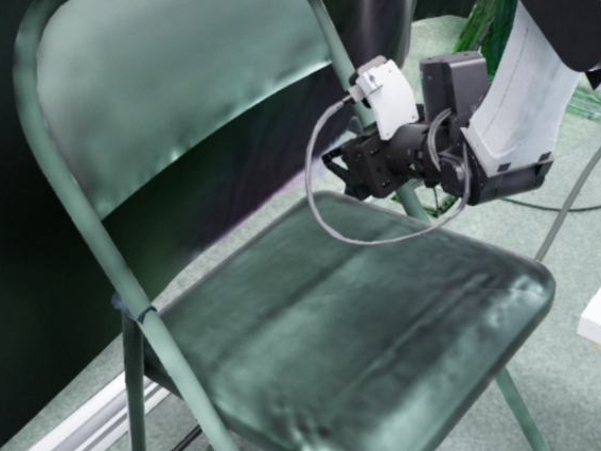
**Question:** What's the 3D distance pixel <21, 341> to the folding chair near <303, 359> in centimeters? Reply in plain English.
**Answer:** The real-world distance between pixel <21, 341> and the folding chair near <303, 359> is approximately 51.5cm.

**Question:** What's the 3D distance pixel <184, 12> to pixel <535, 163> in centimeters? Reply in plain English.
**Answer:** The real-world distance between pixel <184, 12> and pixel <535, 163> is approximately 40.1cm.

**Question:** What's the 3D distance pixel <375, 99> to pixel <402, 226> in centimeters? Reply in plain English.
**Answer:** The real-world distance between pixel <375, 99> and pixel <402, 226> is approximately 23.6cm.

**Question:** What's the 3D distance pixel <310, 236> to pixel <73, 194> in centimeters? Reply in plain English.
**Answer:** The real-world distance between pixel <310, 236> and pixel <73, 194> is approximately 35.2cm.

